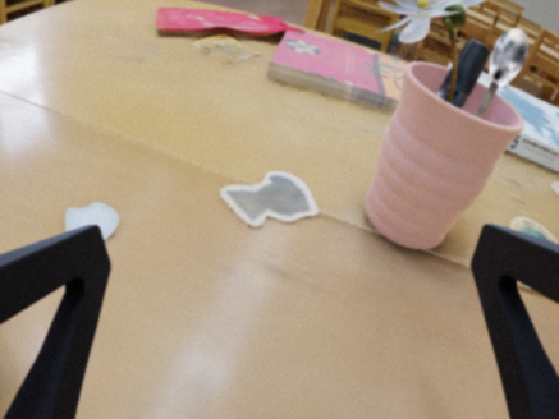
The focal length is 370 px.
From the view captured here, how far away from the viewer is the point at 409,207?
212mm

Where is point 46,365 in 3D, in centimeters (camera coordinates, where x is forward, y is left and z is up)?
(6.6, 5.2, -3.6)

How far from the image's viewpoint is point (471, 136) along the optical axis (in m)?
0.169

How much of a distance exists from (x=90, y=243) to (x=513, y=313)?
0.337 ft

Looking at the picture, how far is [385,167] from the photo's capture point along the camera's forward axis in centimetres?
21.6

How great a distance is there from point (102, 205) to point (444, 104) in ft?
0.664

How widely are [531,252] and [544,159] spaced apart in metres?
0.423

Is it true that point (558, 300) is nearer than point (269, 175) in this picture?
Yes

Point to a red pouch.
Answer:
[215, 18]

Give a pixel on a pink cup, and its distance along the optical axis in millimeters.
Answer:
(435, 183), 193 millimeters

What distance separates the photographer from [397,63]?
0.482 m

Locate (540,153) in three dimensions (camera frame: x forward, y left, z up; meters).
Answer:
(0.374, -0.322, 0.064)

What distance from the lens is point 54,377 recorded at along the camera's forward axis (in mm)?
65

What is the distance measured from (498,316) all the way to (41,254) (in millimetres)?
102

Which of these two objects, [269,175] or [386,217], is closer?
[386,217]

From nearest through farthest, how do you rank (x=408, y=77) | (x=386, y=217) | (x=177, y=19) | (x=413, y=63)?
1. (x=408, y=77)
2. (x=413, y=63)
3. (x=386, y=217)
4. (x=177, y=19)

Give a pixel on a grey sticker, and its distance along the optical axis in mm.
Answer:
[253,202], 239 mm

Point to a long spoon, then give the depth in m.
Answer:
(500, 61), 0.200 m

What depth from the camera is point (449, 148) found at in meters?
0.179

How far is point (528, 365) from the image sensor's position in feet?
0.214

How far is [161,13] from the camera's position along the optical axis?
47.9 cm
